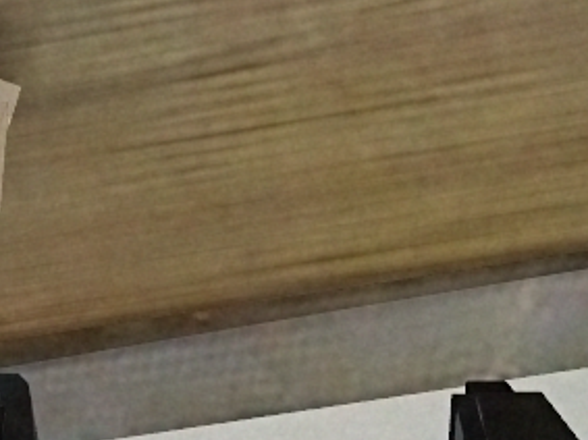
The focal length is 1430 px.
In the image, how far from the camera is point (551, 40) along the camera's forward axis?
1.188 feet

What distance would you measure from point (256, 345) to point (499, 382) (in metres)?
0.247

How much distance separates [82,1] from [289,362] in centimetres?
12.7

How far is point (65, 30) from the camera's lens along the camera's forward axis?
14.16 inches

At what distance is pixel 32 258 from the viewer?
1.311 ft

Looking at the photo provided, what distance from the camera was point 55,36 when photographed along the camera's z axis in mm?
361

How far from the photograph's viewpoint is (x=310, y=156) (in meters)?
0.381

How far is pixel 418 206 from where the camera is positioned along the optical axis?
0.390 metres

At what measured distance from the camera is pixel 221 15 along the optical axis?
0.358m

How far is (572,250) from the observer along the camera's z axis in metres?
0.399

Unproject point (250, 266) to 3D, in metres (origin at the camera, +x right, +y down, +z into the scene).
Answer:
(-0.012, 0.013, 0.401)

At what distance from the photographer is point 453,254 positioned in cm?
39.9

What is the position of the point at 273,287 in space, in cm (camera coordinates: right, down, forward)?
(-0.6, 1.9, 40.6)

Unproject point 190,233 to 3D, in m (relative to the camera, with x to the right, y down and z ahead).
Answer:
(-0.029, 0.004, 0.395)
